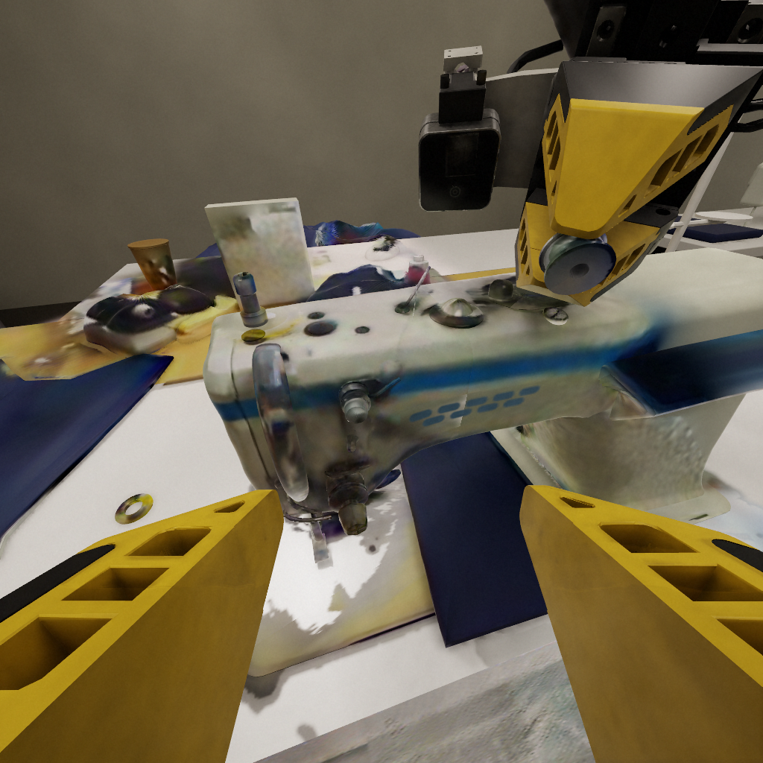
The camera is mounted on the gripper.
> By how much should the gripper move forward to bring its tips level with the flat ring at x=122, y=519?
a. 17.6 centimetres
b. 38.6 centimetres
a
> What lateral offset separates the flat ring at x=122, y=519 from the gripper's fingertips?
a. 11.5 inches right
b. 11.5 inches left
b
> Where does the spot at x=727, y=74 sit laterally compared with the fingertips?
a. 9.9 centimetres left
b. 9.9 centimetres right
b
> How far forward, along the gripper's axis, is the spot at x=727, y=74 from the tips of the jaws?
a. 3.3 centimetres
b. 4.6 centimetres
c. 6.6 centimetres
c
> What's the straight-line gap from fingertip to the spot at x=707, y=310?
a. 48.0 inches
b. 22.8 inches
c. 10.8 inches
c
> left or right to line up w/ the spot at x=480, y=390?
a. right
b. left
a
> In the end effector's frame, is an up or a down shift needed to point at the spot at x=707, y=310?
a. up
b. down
a
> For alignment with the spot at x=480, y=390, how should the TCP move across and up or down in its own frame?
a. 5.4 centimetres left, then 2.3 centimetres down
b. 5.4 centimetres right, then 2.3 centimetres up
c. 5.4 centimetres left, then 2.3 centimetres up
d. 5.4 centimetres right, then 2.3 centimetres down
d
